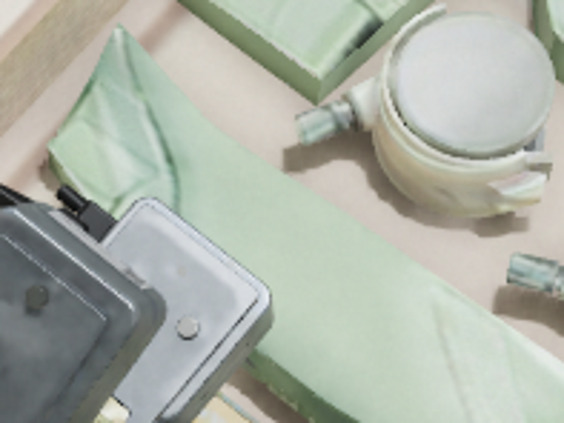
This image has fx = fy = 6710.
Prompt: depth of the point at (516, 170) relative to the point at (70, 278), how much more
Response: 0.3 m

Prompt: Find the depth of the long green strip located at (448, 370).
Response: 1.8 m

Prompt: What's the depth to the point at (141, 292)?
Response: 1.5 m

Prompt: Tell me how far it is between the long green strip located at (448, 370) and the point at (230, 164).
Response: 0.1 m

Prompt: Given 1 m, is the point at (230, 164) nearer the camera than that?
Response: no

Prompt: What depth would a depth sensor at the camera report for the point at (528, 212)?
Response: 1.8 m

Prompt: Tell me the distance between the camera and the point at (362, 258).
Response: 1.8 m

